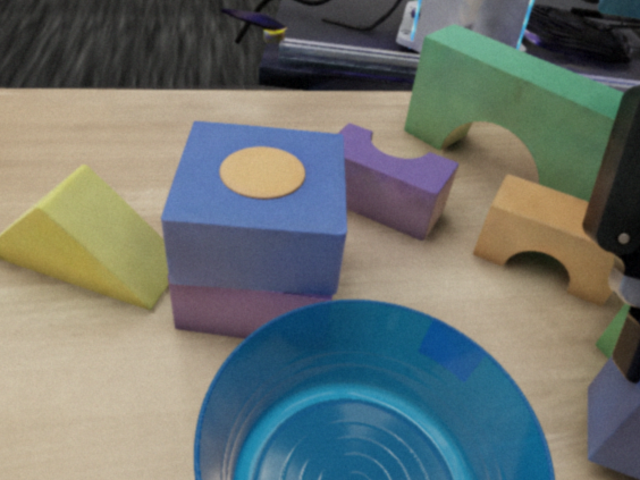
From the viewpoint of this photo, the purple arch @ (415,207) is 318 millimetres away.
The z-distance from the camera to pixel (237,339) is 267 millimetres.
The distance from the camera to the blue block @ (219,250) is 225 millimetres.
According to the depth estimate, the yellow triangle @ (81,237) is 256 millimetres from the camera.
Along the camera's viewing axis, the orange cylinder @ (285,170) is 243 millimetres out.
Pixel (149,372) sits 249 millimetres from the camera.
